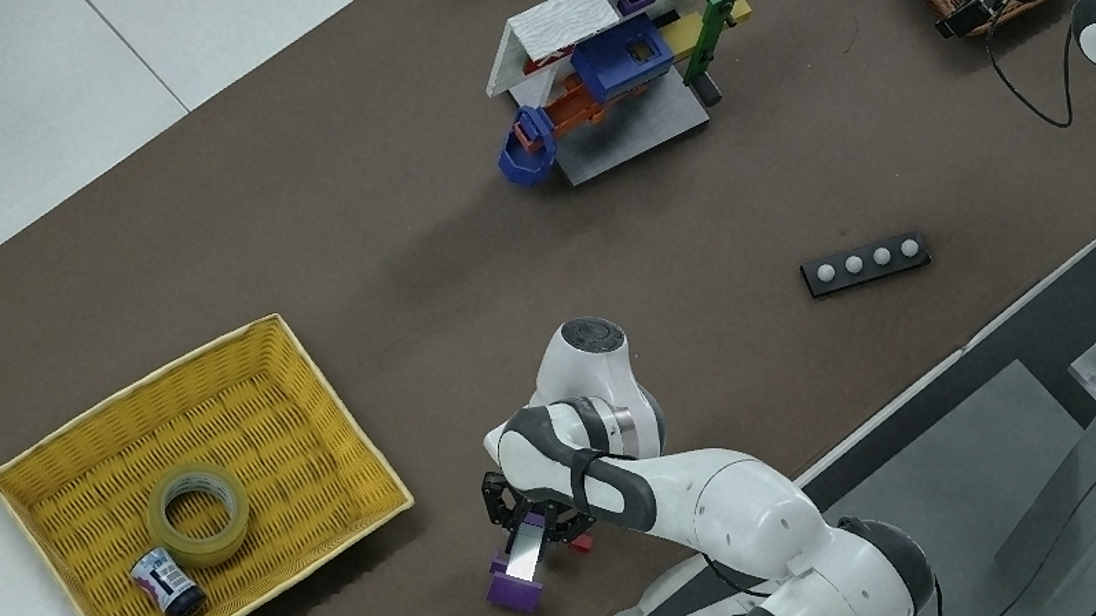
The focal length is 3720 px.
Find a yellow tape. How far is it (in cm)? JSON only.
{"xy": [168, 488], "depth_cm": 416.6}
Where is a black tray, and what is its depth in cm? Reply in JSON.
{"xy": [845, 275], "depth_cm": 449.5}
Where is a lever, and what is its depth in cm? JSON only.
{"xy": [700, 79], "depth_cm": 440.9}
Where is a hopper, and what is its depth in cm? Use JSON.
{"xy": [516, 589], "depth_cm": 419.2}
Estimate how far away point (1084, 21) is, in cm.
410.7
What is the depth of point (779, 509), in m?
3.698
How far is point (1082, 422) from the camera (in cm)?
534.8
